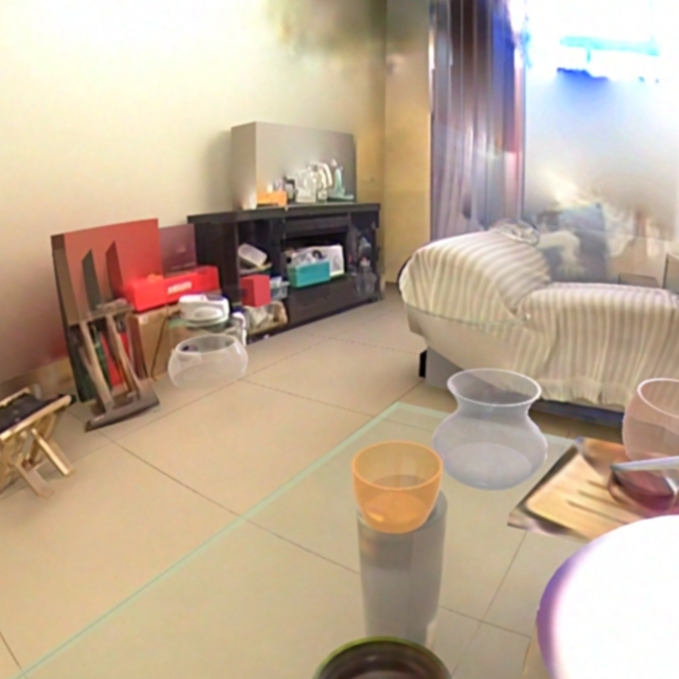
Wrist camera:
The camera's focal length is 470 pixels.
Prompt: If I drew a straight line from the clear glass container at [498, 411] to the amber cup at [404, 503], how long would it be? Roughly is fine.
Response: 11 cm

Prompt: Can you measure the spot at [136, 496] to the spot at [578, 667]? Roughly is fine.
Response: 117 cm

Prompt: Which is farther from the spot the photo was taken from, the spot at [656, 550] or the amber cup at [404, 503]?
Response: the amber cup at [404, 503]

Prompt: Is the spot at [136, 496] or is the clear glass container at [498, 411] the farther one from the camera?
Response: the spot at [136, 496]

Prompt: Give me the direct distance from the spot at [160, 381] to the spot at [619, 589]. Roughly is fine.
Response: 188 cm

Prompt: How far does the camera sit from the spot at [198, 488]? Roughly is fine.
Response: 110 cm

